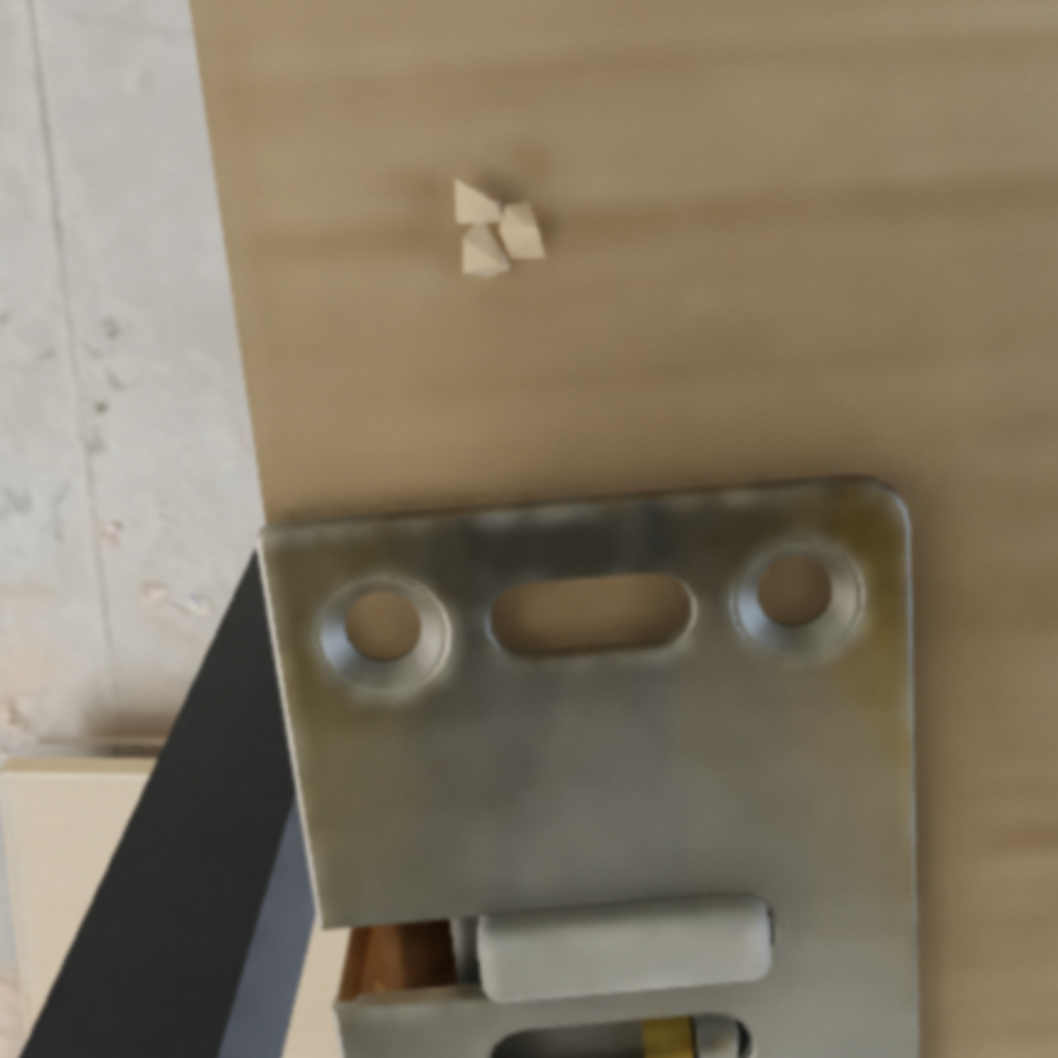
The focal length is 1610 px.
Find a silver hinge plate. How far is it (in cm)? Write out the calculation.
Position in the image: (633, 943)
Edge pixels: (308, 862), (915, 853)
Size in the image = √((915 − 308)² + (862 − 853)²) = 607 px
Real size ≈ 3.6 cm
Distance = focal length × real size / size in the image = 1610 × 3.6 / 607 = 9.5 cm
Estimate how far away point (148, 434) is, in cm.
88.1
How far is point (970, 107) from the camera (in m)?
0.084
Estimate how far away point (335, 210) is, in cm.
8.4
